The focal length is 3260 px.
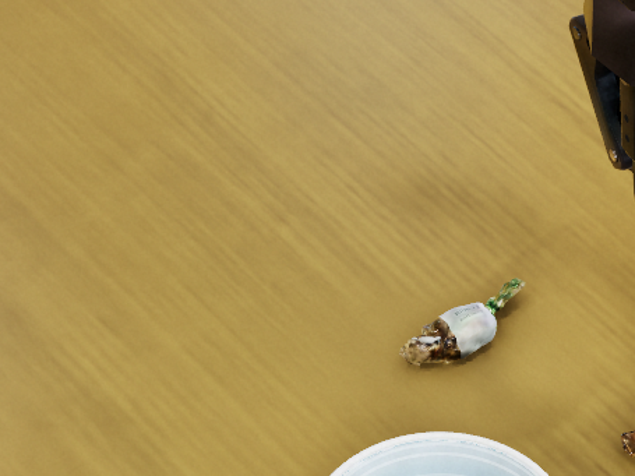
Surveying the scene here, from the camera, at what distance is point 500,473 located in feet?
3.855

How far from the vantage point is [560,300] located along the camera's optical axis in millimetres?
1378

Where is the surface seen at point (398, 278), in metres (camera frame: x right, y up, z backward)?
(0.035, -0.017, -1.392)

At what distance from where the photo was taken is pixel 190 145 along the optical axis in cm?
145.4

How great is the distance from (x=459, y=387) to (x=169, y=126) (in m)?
0.204

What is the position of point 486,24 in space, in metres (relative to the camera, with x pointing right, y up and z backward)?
(0.078, 0.098, -1.498)

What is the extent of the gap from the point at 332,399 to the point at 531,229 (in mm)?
127

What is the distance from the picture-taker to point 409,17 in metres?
1.504

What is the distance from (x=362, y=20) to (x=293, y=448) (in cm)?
25.8

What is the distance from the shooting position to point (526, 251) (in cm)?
139.8

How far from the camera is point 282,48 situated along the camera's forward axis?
4.904ft

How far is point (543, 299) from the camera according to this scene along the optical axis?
1.379m

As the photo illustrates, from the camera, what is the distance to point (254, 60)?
149.0 centimetres

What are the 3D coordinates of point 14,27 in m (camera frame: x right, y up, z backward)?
(-0.140, 0.097, -1.514)

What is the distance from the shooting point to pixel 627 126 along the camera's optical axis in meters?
1.155
